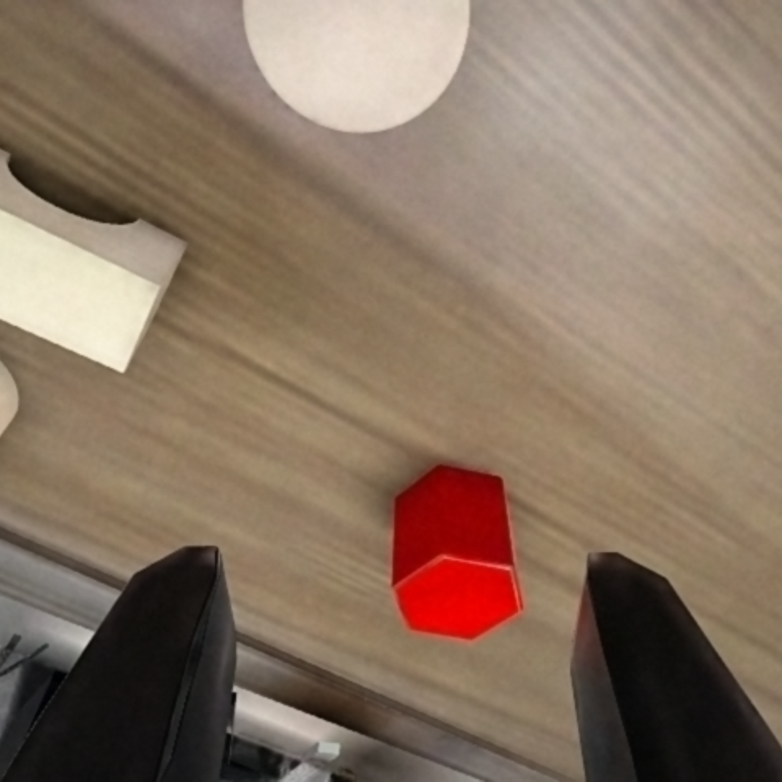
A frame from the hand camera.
Grasp planning: width of the red hexagonal block at column 452, row 515?
[1] 2.4 inches [2] 5.9 inches [3] 3.7 inches [4] 1.5 inches
-> 4
The red hexagonal block at column 452, row 515 length?
[1] 0.5 inches [2] 2.2 inches [3] 1.1 inches
-> 2
Please report the distance between the lens and the red hexagonal block at column 452, row 515.
[1] 4.0 inches [2] 8.9 inches [3] 6.0 inches [4] 13.2 inches
-> 2
